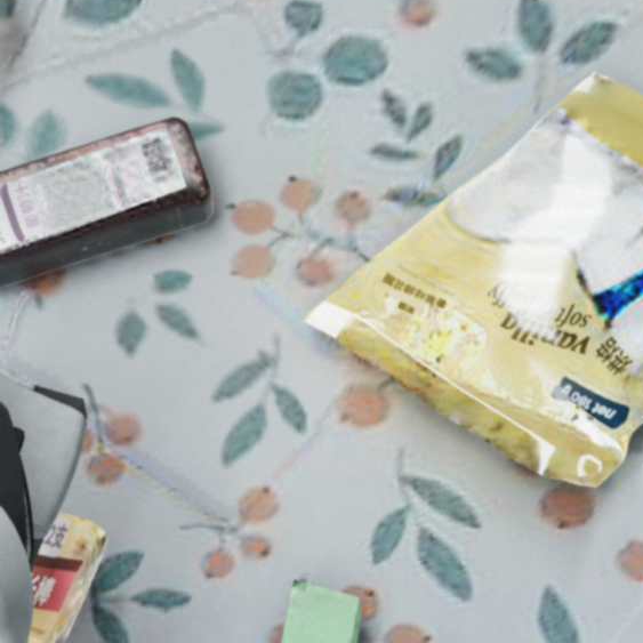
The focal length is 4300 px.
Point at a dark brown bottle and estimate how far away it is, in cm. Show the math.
Location: (66, 206)
Endpoints: (76, 147), (110, 252)
Span in the image = sqrt((110 - 76)^2 + (252 - 147)^2) = 110 px
True span: about 6.1 cm
Distance = focal length * true span / span in the image = 4300 * 6.1 / 110 = 238.5 cm
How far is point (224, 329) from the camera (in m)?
2.333
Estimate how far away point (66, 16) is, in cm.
240.6
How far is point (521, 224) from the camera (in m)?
2.299
